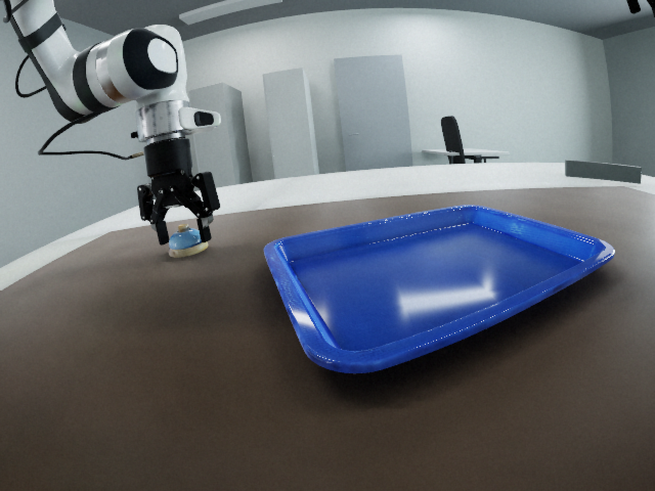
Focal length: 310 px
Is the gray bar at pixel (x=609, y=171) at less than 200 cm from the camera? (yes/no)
yes
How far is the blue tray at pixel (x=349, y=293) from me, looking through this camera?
28.1 cm
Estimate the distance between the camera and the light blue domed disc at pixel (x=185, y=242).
44.7 cm
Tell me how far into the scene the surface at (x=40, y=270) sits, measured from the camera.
47.7 cm
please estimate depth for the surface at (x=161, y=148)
38.8 cm
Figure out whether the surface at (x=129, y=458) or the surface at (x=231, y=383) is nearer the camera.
the surface at (x=129, y=458)
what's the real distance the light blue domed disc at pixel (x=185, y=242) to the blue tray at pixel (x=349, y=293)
29.2 cm
